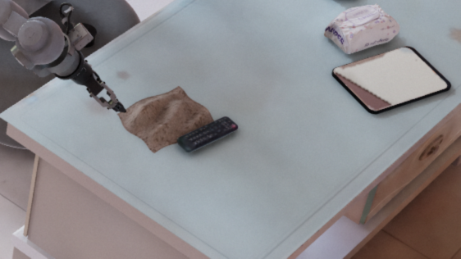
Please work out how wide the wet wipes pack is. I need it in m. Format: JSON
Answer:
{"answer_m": 0.11}
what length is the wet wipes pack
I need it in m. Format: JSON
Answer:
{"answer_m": 0.16}
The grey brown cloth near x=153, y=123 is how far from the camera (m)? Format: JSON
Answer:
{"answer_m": 3.73}
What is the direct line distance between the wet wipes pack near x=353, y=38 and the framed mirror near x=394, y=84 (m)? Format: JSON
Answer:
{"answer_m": 0.15}
